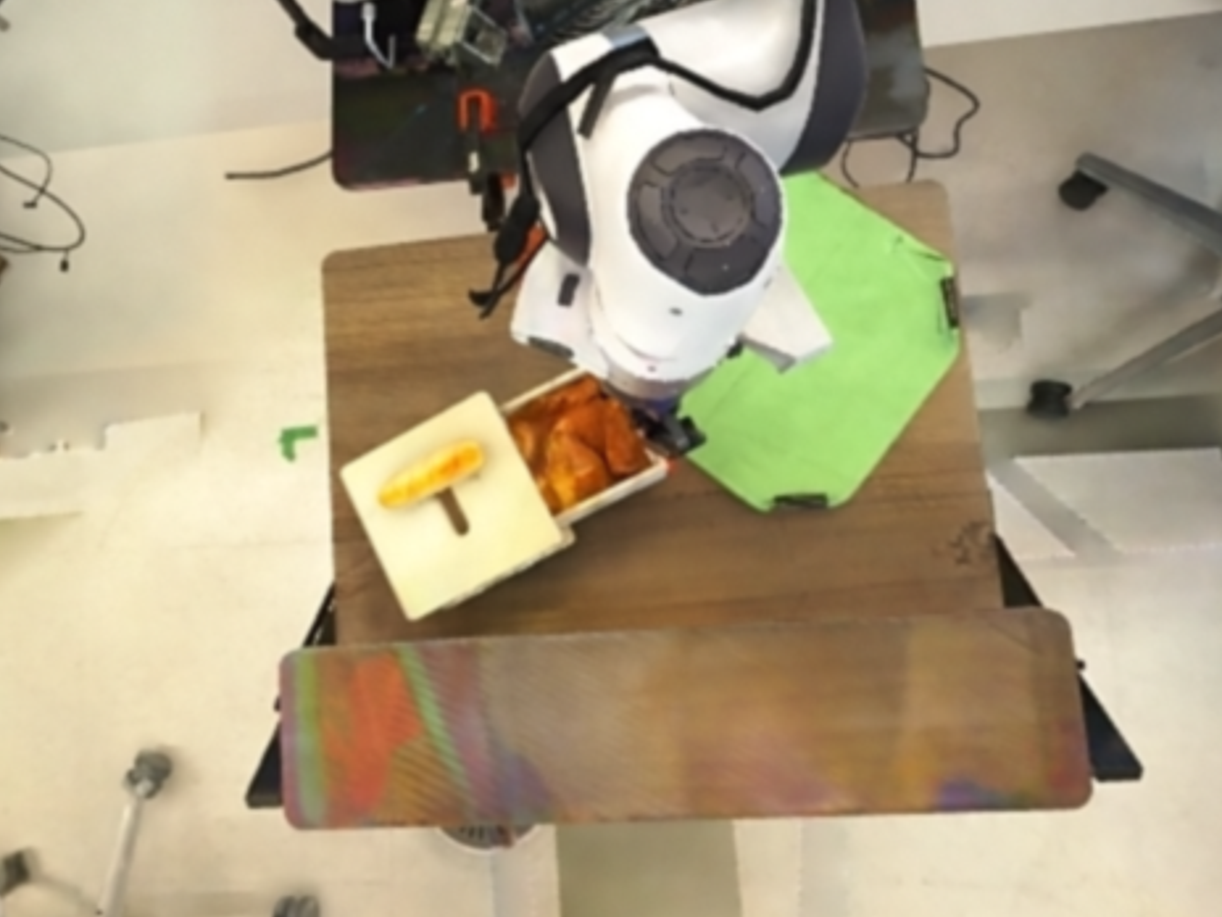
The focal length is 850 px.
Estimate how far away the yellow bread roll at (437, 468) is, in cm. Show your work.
Actual size: about 9.9 cm
Edges: (376, 499), (481, 447)
Size in the image = sqrt((481 - 376)^2 + (499 - 447)^2) = 117 px
Depth = focal length * actual size / size in the image = 850 * 9.9 / 117 = 71.9 cm
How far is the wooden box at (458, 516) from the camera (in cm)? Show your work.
Actual size: about 15.2 cm
Edges: (411, 429), (494, 583)
Size in the image = sqrt((494 - 411)^2 + (583 - 429)^2) = 175 px
Depth = focal length * actual size / size in the image = 850 * 15.2 / 175 = 73.8 cm
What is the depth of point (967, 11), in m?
1.57
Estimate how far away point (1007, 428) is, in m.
1.46
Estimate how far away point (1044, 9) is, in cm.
154.7
